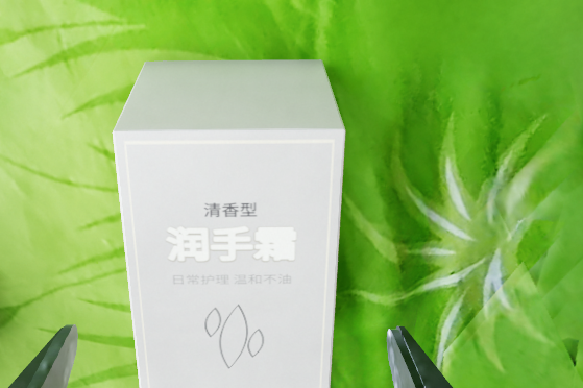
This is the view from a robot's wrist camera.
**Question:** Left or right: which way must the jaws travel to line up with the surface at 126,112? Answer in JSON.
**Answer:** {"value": "left"}

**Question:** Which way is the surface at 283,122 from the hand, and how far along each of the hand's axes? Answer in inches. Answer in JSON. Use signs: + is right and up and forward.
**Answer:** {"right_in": 0.4, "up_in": 1.9, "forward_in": 0.3}

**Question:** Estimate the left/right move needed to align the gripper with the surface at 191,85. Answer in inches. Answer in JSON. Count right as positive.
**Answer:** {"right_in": -0.4}

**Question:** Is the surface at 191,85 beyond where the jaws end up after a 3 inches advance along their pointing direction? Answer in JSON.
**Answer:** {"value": false}

